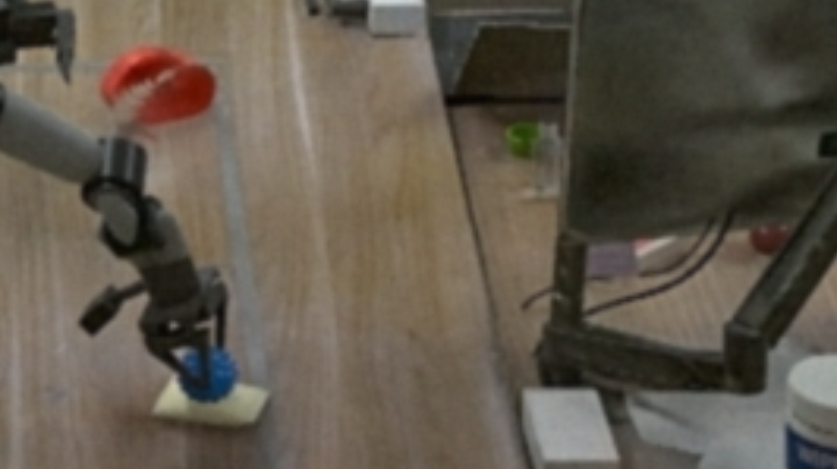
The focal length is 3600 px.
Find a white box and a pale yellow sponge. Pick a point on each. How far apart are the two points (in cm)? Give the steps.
White box: pixel (571, 420), depth ≈ 374.1 cm
Pale yellow sponge: pixel (243, 398), depth ≈ 376.2 cm
Offset across the image ≈ 34.1 cm
Depth offset = 376.2 − 374.1 = 2.1 cm
Distance = √(offset across the image² + depth offset²) = √(34.1² + 2.1²) = 34.2 cm
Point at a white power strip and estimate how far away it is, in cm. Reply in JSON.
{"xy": [404, 7], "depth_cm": 451.5}
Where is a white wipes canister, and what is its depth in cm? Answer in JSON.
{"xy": [829, 442], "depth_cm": 347.4}
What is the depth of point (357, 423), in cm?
375.1
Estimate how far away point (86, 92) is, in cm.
440.4
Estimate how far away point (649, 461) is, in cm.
375.8
